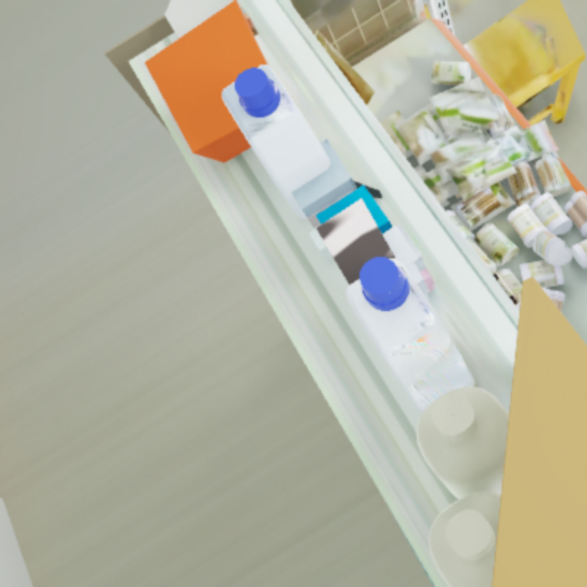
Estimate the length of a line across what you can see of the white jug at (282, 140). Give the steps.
Actual size ≈ 18.8 cm
Opposite edges: (241, 73), (308, 181)
Size in the image = sqrt((308 - 241)^2 + (181 - 73)^2) = 127 px
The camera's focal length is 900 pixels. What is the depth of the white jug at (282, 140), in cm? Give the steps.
Depth = focal length * actual size / size in the image = 900 * 18.8 / 127 = 133.2 cm
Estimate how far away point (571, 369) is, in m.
0.94
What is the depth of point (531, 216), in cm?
175.6
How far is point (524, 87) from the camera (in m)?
2.69
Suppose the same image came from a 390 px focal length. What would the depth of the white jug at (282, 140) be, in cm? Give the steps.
Depth = focal length * actual size / size in the image = 390 * 18.8 / 127 = 57.7 cm
